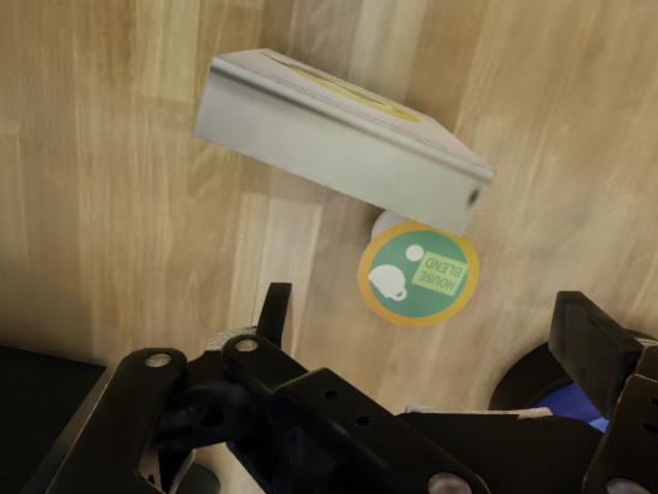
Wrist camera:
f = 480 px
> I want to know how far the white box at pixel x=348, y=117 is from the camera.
12.6 centimetres
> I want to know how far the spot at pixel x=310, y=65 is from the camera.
21.2 centimetres
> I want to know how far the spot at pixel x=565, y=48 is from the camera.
20.6 centimetres
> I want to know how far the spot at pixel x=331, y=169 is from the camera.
13.2 centimetres
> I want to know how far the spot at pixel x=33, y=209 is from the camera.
24.3 centimetres
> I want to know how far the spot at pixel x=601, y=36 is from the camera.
20.4 centimetres
